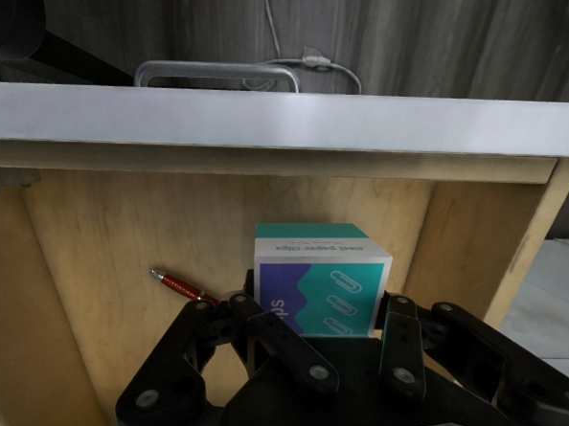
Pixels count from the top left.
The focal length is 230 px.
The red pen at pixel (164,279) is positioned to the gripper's left.
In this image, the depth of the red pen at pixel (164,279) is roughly 220 millimeters.
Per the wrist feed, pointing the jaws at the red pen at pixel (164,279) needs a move down.
